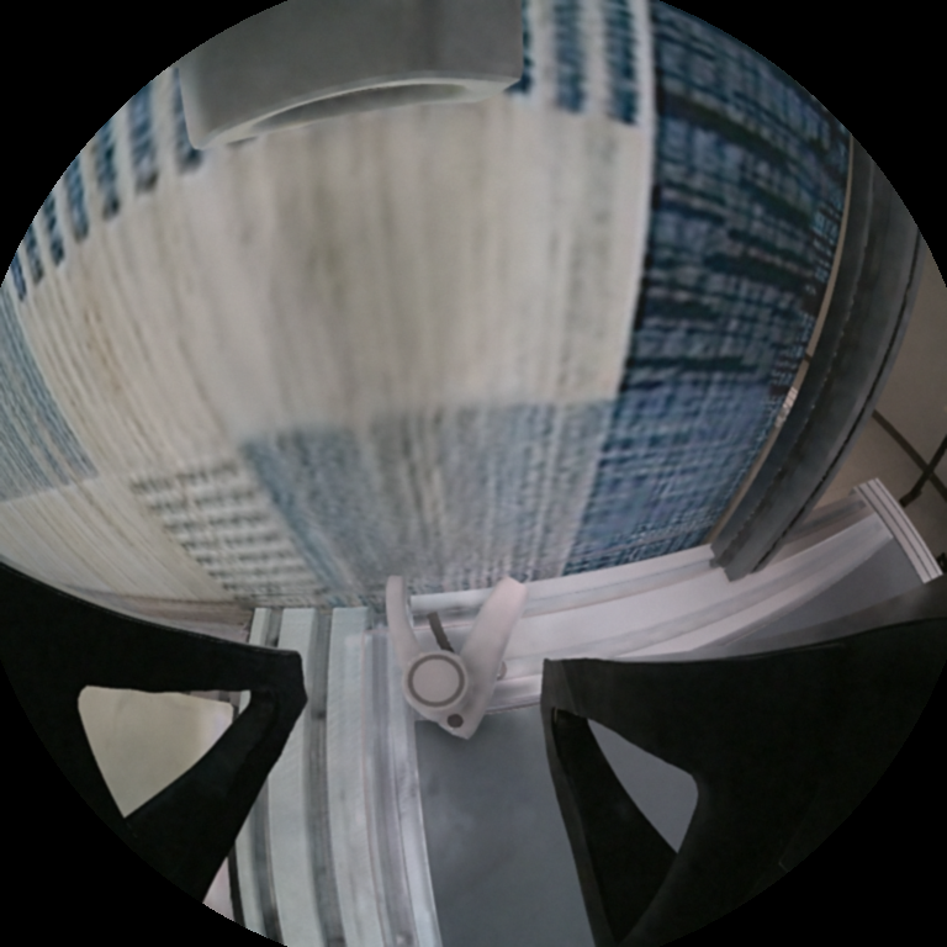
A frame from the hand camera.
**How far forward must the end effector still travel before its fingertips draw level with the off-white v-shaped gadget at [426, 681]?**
0.045 m

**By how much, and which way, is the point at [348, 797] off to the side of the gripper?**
left 0.039 m

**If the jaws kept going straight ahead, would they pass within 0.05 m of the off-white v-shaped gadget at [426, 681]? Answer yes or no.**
yes

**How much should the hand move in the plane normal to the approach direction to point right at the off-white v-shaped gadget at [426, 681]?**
left 0.004 m, down 0.019 m

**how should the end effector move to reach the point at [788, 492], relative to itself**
right 0.160 m, up 0.046 m, forward 0.045 m

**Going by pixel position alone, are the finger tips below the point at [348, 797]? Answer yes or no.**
no

